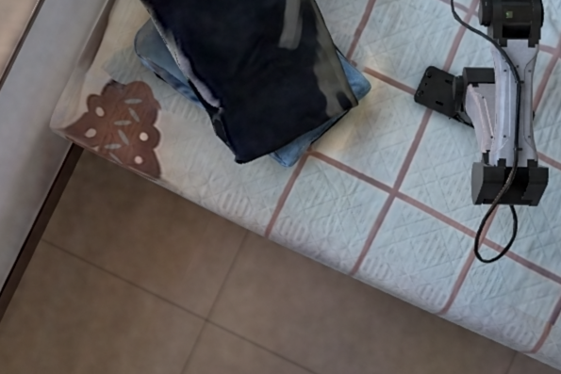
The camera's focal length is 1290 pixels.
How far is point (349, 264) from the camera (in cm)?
223.1
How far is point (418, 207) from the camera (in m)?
2.199
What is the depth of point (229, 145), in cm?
213.9
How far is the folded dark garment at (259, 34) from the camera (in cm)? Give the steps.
True size: about 25.2 cm
Edge pixels: (182, 73), (318, 6)
Size in pixels = sqrt((318 - 182)^2 + (73 - 6)^2) = 152 px
Depth = focal length * true size / size in pixels = 1290 * 25.2 / 152 = 213.9 cm
